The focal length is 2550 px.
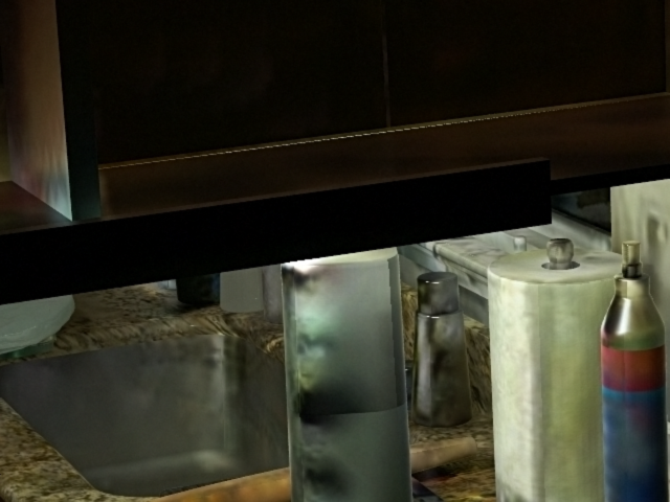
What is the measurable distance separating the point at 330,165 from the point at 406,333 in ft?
3.71

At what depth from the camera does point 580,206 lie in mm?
3175

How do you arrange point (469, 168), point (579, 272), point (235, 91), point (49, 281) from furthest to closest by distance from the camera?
point (579, 272) → point (235, 91) → point (469, 168) → point (49, 281)

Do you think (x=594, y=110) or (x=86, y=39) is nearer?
(x=86, y=39)

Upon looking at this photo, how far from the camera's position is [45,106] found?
2244mm

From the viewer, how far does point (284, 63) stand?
2.49 meters

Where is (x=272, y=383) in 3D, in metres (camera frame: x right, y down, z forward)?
(-0.090, 0.192, 3.699)

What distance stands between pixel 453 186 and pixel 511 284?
54.0 centimetres

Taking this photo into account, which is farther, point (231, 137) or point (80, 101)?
point (231, 137)

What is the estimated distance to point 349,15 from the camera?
2.51m

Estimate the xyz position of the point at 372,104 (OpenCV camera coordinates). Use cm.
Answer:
(3.7, -14.7, 253.9)

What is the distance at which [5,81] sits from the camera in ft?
7.75

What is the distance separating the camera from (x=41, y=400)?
3.76m

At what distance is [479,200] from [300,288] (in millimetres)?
215

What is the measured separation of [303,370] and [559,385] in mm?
467

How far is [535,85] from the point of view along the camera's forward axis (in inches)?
102.59

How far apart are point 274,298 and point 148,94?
1.33m

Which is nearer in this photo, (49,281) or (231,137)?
(49,281)

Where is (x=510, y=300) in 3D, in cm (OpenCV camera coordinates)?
(19.1, 5.4, 277.3)

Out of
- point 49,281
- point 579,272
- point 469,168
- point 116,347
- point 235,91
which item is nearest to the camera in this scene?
point 49,281

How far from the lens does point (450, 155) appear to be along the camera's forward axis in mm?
2406

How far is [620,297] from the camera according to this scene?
2599mm

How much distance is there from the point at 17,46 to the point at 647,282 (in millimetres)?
707
